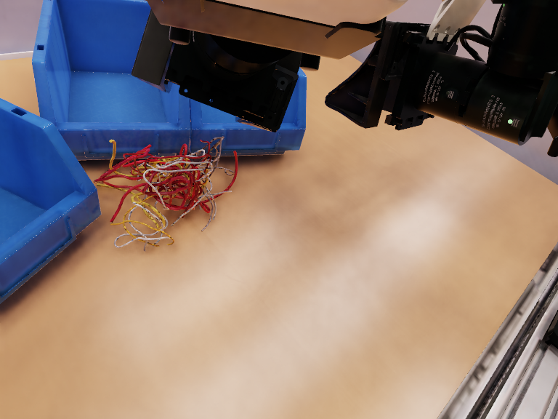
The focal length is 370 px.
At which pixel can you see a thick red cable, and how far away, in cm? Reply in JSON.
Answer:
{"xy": [177, 178], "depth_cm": 36.2}

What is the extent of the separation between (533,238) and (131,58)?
66.0 cm

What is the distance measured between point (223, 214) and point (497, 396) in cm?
33.6

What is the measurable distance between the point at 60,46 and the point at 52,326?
36.7cm

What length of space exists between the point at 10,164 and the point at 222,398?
292 millimetres

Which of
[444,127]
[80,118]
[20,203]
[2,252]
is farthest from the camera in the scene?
[444,127]

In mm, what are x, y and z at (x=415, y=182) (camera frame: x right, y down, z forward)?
(209, -42, 574)

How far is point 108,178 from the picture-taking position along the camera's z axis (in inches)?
15.30

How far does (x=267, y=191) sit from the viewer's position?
484mm

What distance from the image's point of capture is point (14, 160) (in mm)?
349

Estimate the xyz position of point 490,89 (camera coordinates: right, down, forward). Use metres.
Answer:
(0.179, -0.102, 0.317)

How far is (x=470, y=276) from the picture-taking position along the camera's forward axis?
1.509 ft

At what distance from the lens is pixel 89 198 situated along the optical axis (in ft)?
1.121

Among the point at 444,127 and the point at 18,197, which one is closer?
the point at 18,197

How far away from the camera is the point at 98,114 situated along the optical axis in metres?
0.510

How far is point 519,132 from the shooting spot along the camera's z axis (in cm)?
31.0

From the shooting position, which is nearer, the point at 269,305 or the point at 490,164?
the point at 269,305

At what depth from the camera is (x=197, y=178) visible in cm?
38.8
